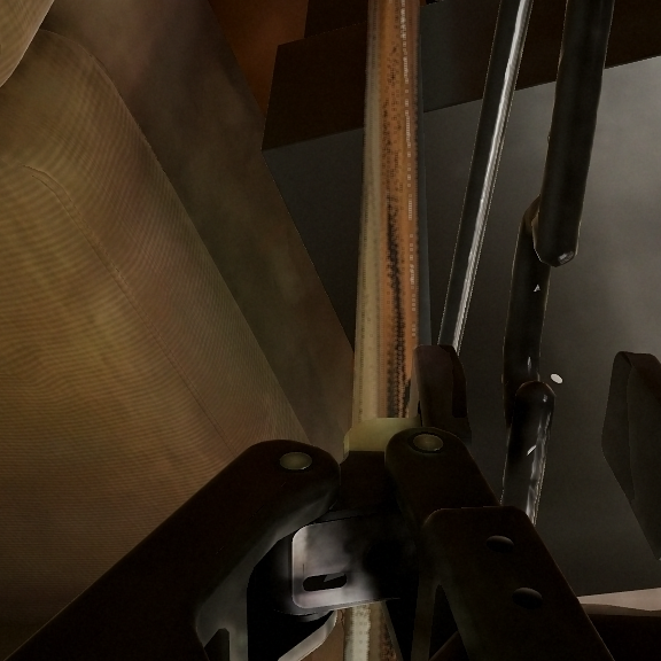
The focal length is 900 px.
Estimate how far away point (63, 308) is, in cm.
52.7
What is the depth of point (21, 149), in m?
0.469
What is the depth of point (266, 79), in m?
0.949
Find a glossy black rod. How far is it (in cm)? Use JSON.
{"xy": [572, 148], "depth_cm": 13.6}
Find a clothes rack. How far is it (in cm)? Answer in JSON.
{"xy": [389, 352], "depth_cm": 27.7}
